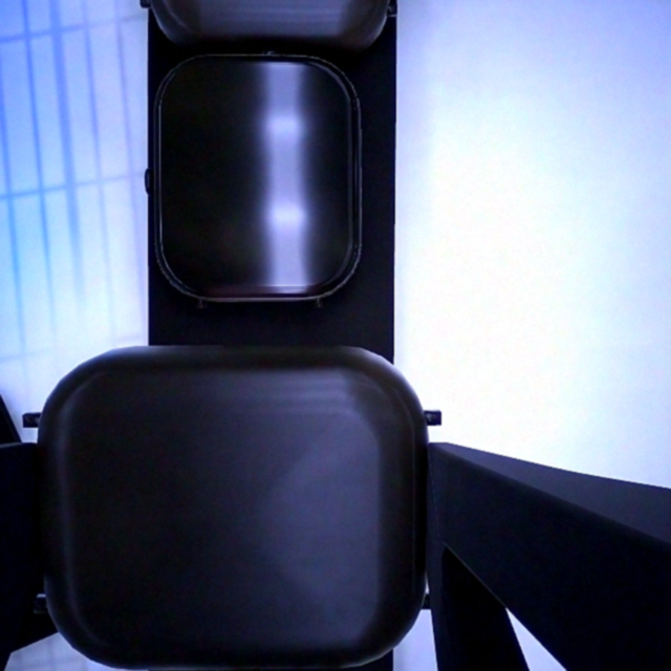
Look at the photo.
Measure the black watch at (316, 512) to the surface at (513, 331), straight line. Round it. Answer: 8 centimetres
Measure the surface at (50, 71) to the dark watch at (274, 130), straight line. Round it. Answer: 5 centimetres
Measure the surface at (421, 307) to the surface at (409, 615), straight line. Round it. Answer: 8 centimetres
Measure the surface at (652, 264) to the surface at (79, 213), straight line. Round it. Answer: 13 centimetres
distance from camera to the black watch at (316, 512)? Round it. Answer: 8 centimetres
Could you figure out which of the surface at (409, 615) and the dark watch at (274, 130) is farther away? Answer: the dark watch at (274, 130)
